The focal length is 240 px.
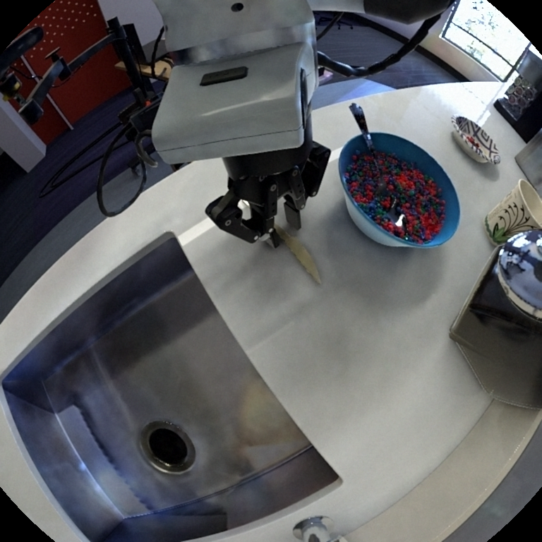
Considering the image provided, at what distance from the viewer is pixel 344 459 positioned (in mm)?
212

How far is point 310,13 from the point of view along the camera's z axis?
7.0 cm

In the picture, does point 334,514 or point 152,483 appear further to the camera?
point 152,483

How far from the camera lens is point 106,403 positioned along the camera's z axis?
0.36m

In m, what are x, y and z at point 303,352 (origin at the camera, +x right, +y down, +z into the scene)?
(0.036, 0.090, 0.252)

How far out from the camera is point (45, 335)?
26.3 cm

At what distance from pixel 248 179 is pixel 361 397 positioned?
25.6 cm

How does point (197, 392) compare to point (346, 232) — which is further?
point (197, 392)

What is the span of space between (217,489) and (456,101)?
1.14 meters

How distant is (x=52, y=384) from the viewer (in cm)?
36.0

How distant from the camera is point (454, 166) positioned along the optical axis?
0.34 metres

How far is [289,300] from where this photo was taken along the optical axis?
0.881 feet

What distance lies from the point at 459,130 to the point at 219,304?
0.57 m

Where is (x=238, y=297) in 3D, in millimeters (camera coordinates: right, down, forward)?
(-37, 30, 269)

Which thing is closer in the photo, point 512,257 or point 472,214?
point 512,257

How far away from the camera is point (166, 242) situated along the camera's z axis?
318 mm

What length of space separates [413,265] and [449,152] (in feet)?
0.99
